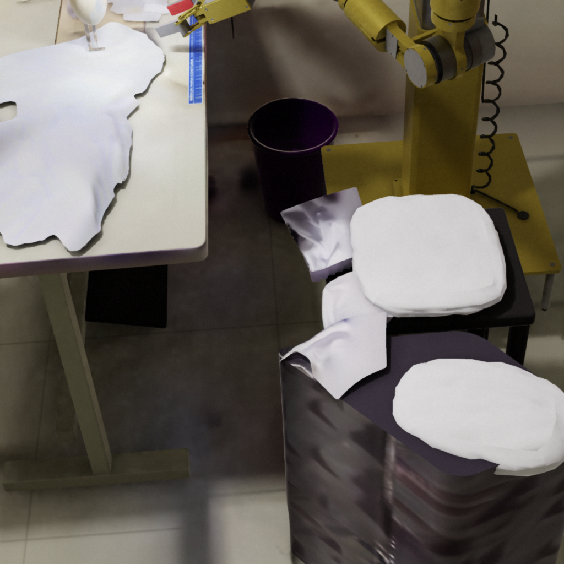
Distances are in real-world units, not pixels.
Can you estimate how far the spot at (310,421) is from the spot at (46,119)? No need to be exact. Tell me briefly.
0.7 meters
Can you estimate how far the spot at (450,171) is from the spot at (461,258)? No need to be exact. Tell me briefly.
0.6 meters
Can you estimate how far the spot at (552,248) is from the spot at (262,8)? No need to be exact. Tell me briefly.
1.1 meters
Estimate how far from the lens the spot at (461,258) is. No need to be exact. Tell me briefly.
Maybe 2.0 meters.
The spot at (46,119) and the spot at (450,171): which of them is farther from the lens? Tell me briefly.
The more distant is the spot at (450,171).
